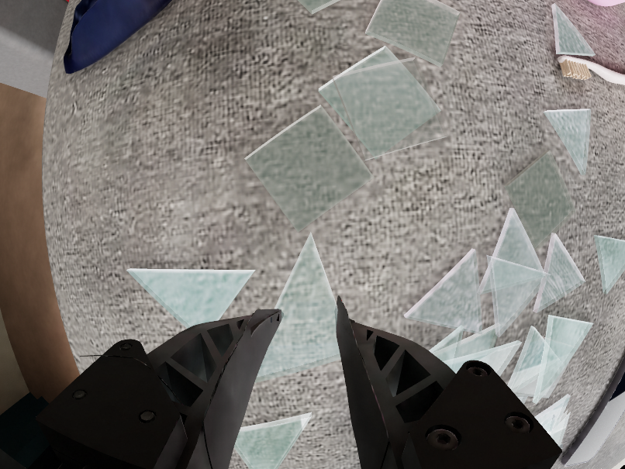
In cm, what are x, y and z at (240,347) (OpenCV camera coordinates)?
(-2.0, 3.1, 7.6)

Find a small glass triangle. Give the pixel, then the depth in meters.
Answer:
(508, 296), 0.155 meters

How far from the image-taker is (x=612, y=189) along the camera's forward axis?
0.155 metres

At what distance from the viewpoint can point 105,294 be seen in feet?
0.554

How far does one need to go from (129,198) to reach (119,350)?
0.457ft

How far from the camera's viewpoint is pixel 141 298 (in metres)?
0.168

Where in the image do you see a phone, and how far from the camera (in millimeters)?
[609,418], 170 millimeters

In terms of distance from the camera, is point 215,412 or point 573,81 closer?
point 215,412

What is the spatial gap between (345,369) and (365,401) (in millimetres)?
31

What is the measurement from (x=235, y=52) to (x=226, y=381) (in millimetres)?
171

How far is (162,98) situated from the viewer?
155 millimetres

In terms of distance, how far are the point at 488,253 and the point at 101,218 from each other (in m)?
0.250

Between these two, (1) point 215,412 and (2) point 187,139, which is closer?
(1) point 215,412

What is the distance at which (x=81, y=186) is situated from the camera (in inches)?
6.35

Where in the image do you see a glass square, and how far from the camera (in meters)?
(402, 116), 0.146 meters

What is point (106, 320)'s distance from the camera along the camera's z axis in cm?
17.1

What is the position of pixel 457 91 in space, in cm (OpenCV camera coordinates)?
(8.7, -8.8, 15.3)

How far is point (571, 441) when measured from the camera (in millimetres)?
183

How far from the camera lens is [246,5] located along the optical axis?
0.148 m

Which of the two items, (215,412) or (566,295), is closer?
(215,412)
